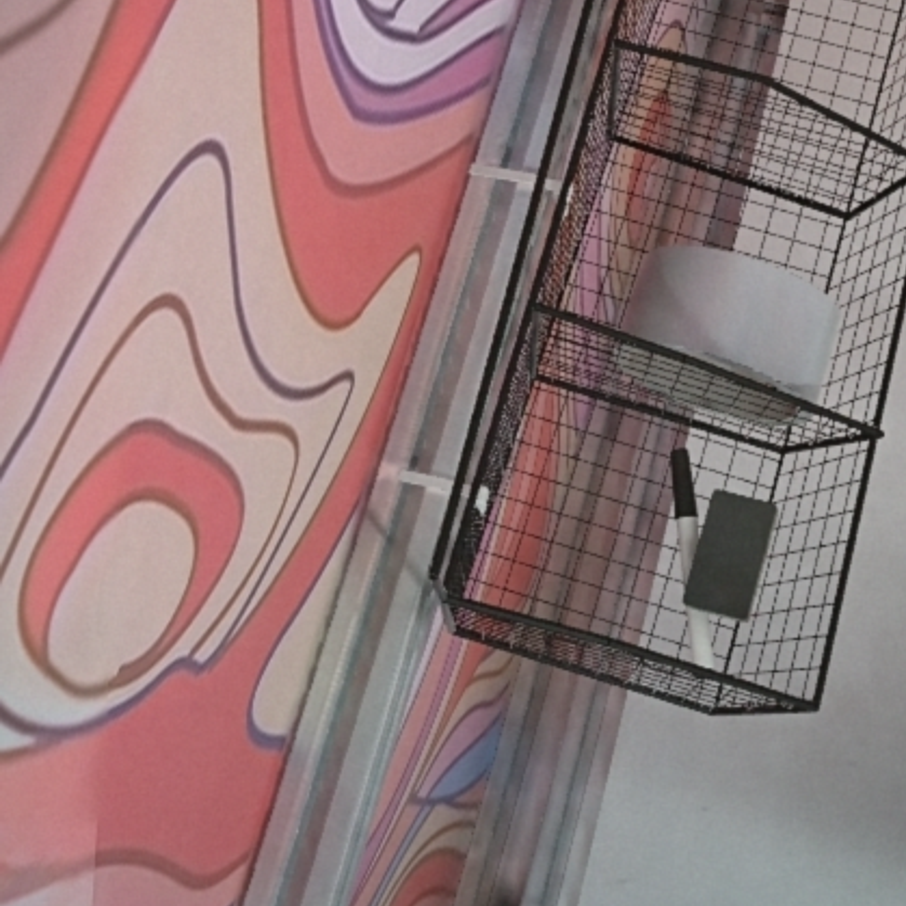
**Question:** width check, the dark eraser vs 7 centimetres: is it wider
**Answer:** No

**Question:** How far is the black wire basket at (453, 602) from where the picture was taken? Roughly is fine. Write numbers in words.
**Answer:** Sixty-seven centimetres

**Question:** What's the overall length of the dark eraser? Roughly is fine. Write numbers in words.
**Answer:** Five centimetres

